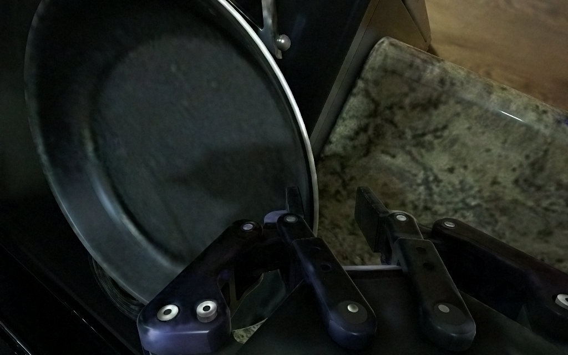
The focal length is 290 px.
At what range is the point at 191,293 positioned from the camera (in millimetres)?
83

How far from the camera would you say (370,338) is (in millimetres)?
68

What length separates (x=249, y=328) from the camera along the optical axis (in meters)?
0.391

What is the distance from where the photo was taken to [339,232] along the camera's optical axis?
0.278m

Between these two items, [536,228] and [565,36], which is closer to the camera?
[536,228]

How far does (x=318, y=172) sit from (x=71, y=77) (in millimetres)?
231

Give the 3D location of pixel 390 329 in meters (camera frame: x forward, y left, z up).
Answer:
(0.075, -0.028, -0.040)

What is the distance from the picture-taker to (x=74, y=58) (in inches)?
9.38

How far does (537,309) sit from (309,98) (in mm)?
148

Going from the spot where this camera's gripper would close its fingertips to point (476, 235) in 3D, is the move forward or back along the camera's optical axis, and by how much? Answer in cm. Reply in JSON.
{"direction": "back", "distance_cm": 5.9}

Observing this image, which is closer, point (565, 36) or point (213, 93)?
point (213, 93)

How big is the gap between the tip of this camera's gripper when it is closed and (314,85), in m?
0.073

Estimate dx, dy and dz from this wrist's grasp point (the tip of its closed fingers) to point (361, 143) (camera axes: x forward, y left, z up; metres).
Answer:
(0.068, -0.039, 0.041)

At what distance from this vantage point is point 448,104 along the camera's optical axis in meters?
0.203

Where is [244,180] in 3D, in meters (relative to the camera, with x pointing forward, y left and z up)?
(0.224, 0.030, -0.002)

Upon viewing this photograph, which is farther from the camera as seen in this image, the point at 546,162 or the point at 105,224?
the point at 105,224

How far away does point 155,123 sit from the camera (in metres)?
0.246

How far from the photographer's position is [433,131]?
21.3cm

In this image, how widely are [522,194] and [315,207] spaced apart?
157 millimetres

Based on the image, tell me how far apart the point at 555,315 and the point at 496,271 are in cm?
2.4

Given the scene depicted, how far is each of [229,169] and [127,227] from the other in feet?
0.512

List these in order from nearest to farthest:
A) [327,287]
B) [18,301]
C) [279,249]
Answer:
[327,287], [279,249], [18,301]

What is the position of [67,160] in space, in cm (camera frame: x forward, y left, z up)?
(28.1, 21.1, 1.7)

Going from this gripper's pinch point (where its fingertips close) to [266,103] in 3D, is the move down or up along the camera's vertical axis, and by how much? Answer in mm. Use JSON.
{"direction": "up", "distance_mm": 63}

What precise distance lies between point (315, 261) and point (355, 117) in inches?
6.71

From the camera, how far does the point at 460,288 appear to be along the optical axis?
11.8 centimetres

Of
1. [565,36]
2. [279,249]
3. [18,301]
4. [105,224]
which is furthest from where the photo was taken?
[565,36]
